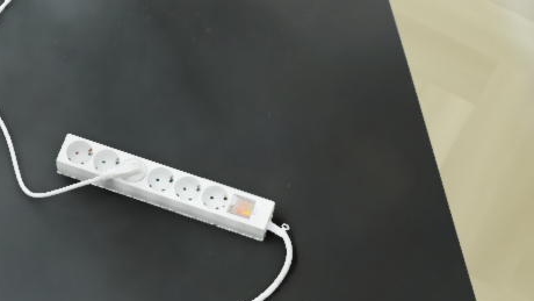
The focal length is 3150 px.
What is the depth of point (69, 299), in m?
4.529
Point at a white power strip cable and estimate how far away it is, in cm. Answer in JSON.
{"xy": [286, 241], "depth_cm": 455.1}
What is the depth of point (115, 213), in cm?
458.9
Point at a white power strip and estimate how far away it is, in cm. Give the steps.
Pixel: (251, 215)
Opposite edges: (168, 208), (180, 170)
Size in the image = √((180 − 168)² + (208 − 170)²) = 40 px
Physical size ≈ 5.8 cm
Distance from the camera = focal length × physical size ÷ size in the image = 3150 × 5.8 ÷ 40 = 456.8 cm
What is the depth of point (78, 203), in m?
4.596
